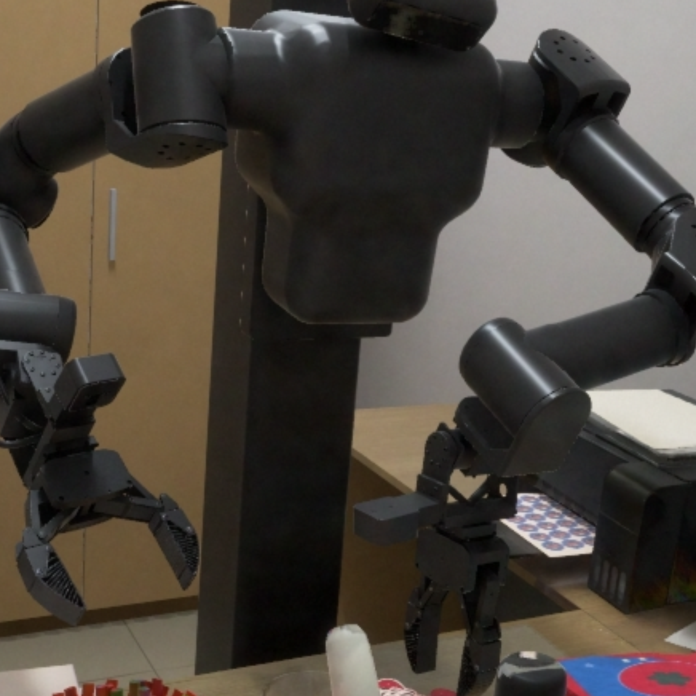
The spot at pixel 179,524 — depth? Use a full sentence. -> The spot at pixel 179,524 appears at a camera distance of 3.7 ft.
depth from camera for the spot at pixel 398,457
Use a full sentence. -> The spot at pixel 398,457 sits 6.7 ft from the camera.
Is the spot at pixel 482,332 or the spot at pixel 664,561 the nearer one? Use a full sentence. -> The spot at pixel 482,332 and the spot at pixel 664,561 differ in depth, and the closer of them is the spot at pixel 482,332.
